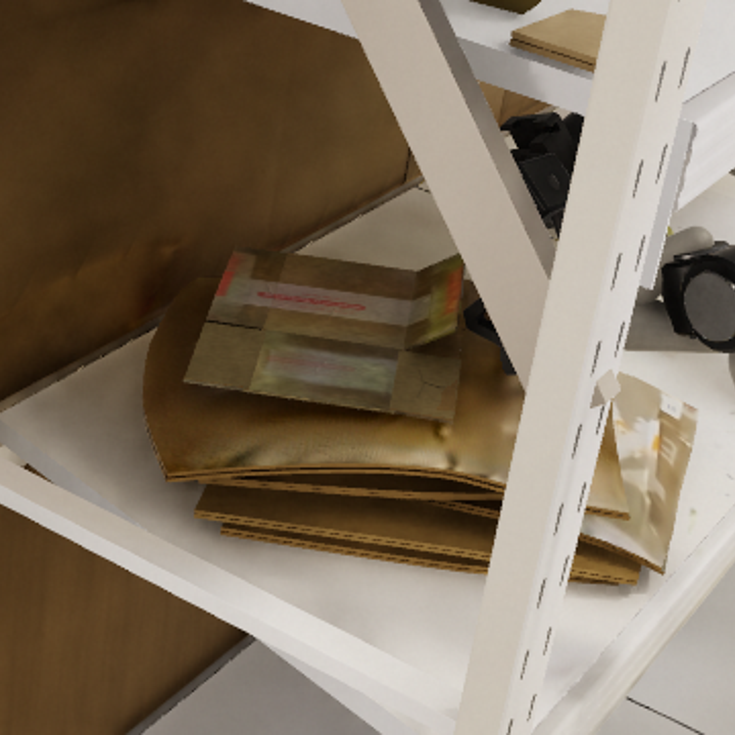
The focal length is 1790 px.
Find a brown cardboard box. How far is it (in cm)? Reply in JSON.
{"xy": [256, 331], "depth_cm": 132.5}
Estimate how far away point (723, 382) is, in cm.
156.6
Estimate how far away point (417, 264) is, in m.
1.693
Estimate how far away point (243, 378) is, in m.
1.266
